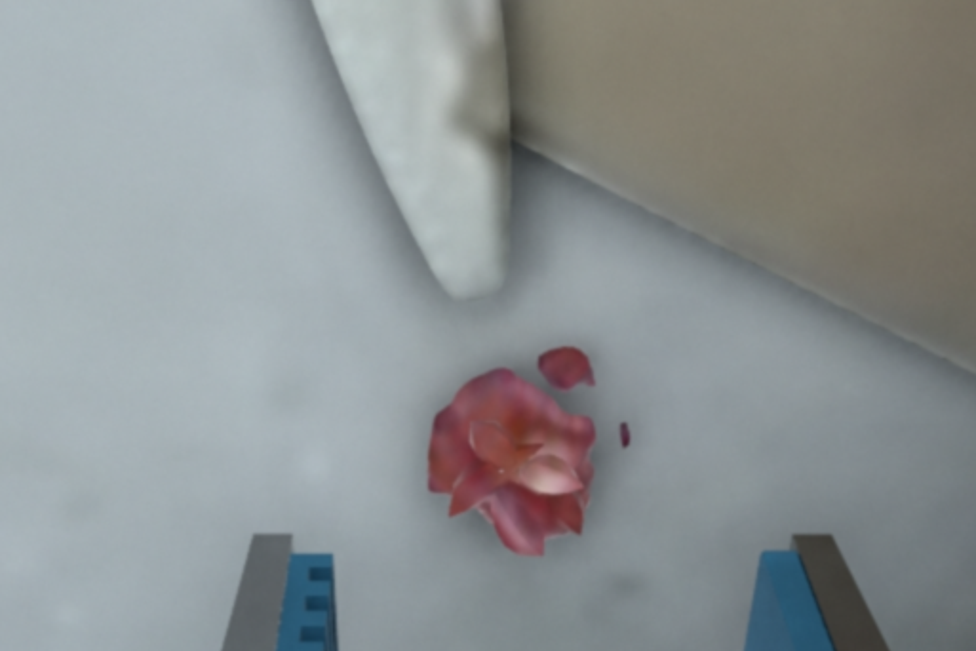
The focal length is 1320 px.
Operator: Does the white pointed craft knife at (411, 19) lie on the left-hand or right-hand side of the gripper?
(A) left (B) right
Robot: A
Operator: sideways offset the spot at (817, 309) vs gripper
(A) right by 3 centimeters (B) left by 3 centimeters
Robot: A
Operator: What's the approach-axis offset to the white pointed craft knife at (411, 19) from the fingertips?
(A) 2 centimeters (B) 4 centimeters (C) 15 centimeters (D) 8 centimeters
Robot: A
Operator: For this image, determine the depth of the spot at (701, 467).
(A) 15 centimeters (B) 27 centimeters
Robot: A
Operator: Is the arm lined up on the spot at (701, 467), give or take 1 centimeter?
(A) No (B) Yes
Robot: A
